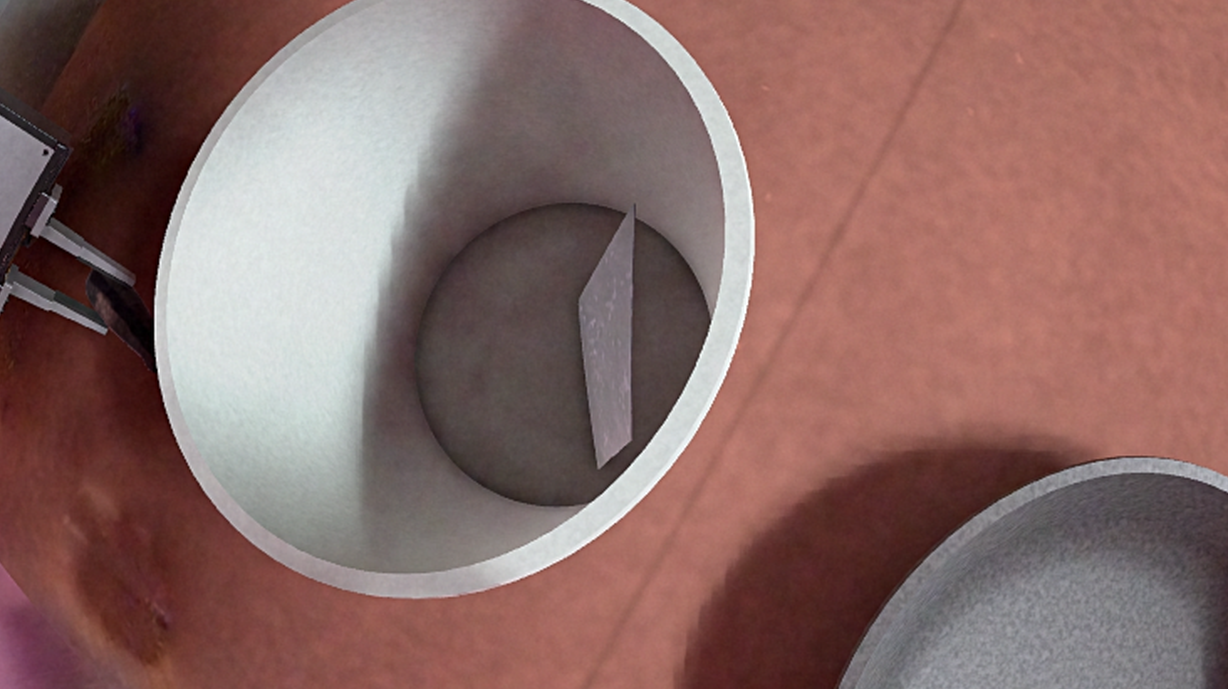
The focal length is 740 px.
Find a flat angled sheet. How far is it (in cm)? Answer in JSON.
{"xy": [614, 270], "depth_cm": 30.5}
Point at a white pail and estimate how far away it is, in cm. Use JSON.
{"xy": [381, 277], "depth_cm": 35.7}
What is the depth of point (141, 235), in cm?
44.6
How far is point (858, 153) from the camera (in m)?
0.384
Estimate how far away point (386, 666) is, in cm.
40.4
